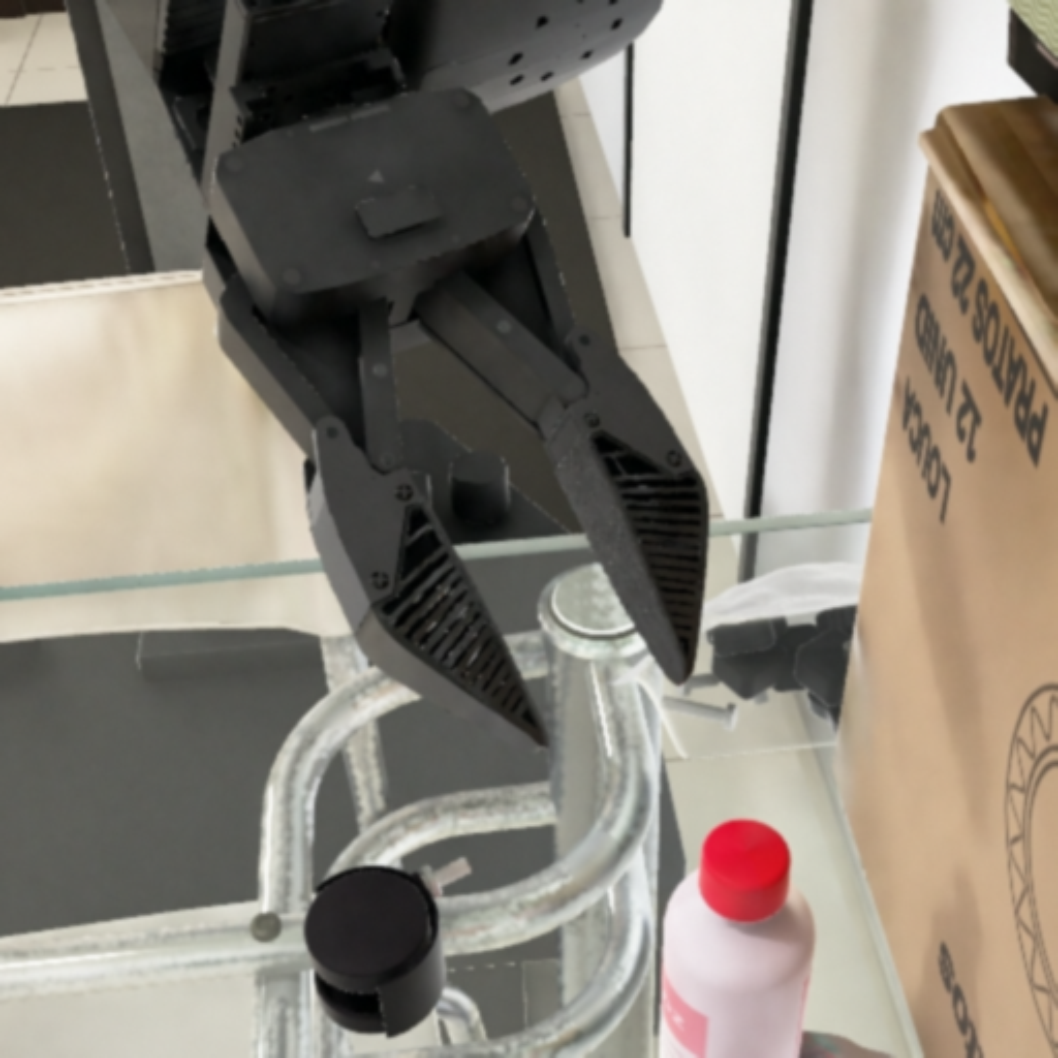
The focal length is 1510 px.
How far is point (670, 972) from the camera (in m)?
0.417
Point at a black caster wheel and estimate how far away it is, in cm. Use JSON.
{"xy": [362, 916], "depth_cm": 46.6}
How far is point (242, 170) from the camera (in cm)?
38.8
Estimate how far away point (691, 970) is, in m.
0.405
